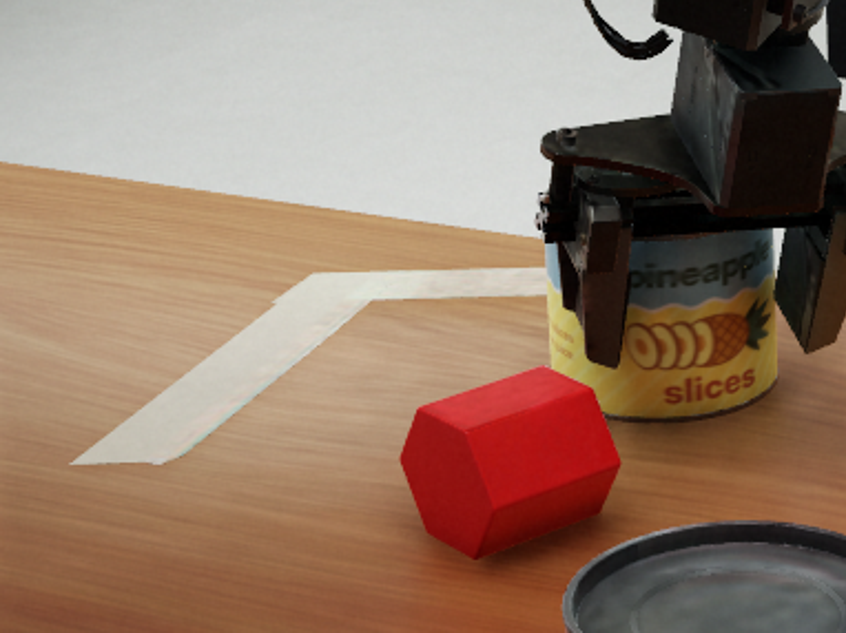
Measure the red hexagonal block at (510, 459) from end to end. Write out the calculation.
Physical span: about 5.4 cm
Edge pixels: (414, 496), (606, 423)
Apparent span = sqrt((606 - 414)^2 + (496 - 423)^2) = 205 px
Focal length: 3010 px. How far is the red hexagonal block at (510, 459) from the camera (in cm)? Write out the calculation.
Depth = focal length * physical span / apparent span = 3010 * 5.4 / 205 = 79.3 cm
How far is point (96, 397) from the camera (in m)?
0.88
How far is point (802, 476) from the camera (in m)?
0.81
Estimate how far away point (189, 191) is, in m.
1.06
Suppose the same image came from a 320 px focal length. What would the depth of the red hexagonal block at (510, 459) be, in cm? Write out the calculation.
Depth = focal length * physical span / apparent span = 320 * 5.4 / 205 = 8.4 cm
